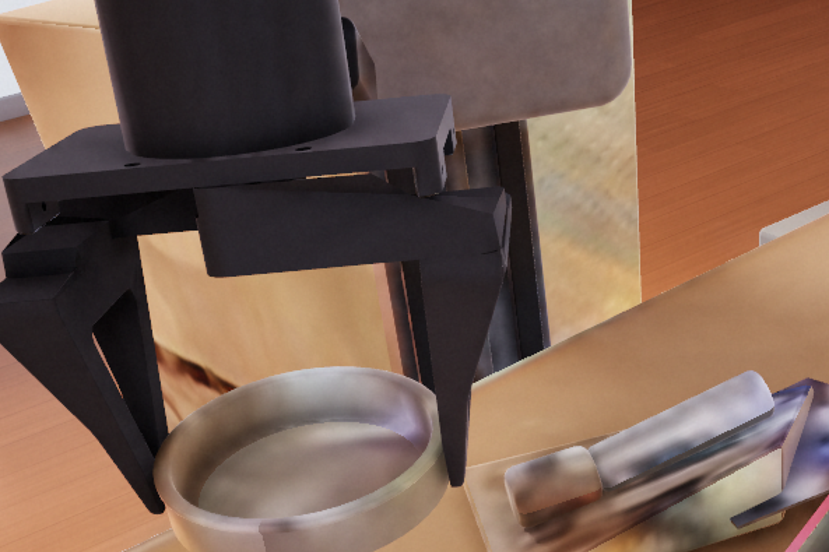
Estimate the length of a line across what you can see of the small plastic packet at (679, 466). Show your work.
Actual span ≈ 5.8 cm
Opposite edges: (660, 412), (706, 544)
Span in pixels = √((706 - 660)² + (544 - 412)²) = 140 px
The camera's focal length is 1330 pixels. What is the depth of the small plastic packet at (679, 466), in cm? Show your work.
Distance from the camera = focal length · actual span / span in pixels = 1330 · 5.8 / 140 = 55.1 cm
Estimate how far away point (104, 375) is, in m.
0.34
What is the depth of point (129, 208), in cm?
35.7
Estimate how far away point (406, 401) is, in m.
0.39
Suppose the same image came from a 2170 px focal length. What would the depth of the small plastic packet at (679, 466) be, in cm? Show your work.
Distance from the camera = focal length · actual span / span in pixels = 2170 · 5.8 / 140 = 89.9 cm
